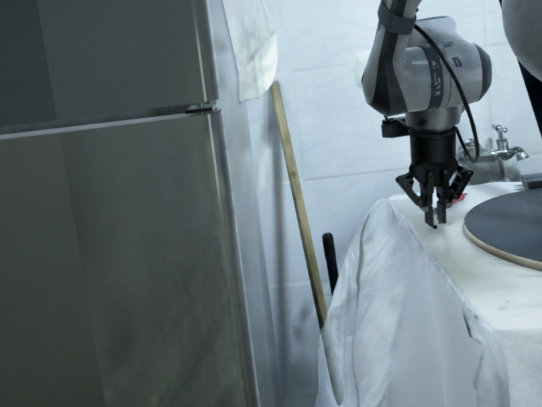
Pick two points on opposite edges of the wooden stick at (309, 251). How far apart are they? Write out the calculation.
Physical span ≈ 68.1 cm
Edge pixels: (275, 83), (341, 404)
Apparent span = √((341 - 275)² + (404 - 83)²) = 328 px
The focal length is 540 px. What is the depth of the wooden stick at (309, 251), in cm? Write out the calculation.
Depth = focal length × physical span / apparent span = 540 × 68.1 / 328 = 112.1 cm
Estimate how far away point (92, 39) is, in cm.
58.9
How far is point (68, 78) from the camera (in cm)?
59.5
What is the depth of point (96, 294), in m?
0.629
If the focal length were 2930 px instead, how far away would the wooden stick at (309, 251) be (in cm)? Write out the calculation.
Depth = focal length × physical span / apparent span = 2930 × 68.1 / 328 = 608.3 cm
